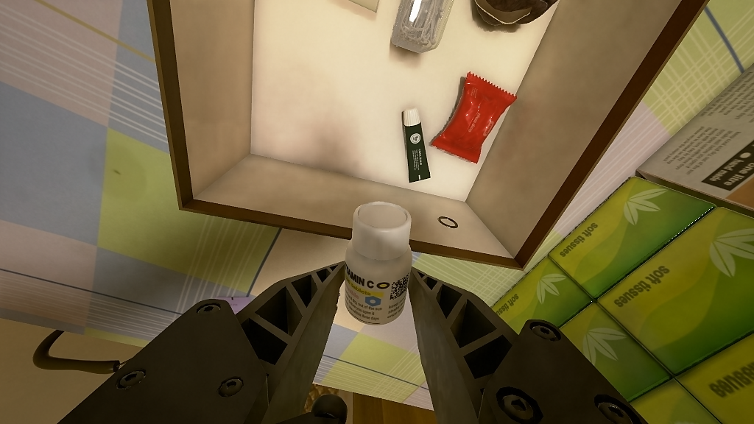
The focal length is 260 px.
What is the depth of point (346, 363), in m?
0.430
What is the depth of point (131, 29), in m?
0.202
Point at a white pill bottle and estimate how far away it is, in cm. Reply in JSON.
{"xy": [382, 297], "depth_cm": 10.1}
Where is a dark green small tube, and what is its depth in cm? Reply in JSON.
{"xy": [413, 154], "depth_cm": 25.6}
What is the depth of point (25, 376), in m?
0.586
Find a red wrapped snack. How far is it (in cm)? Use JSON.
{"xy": [490, 101], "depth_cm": 22.9}
